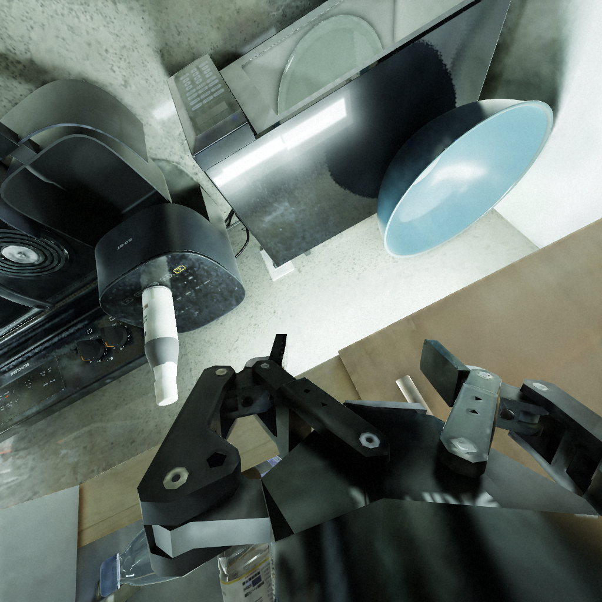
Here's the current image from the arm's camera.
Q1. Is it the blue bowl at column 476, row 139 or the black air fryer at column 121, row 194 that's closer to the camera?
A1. the blue bowl

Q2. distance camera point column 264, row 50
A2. 438 millimeters

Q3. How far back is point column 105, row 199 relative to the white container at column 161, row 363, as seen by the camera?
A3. 162 millimeters

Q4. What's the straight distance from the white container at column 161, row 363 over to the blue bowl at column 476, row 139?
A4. 706 millimeters

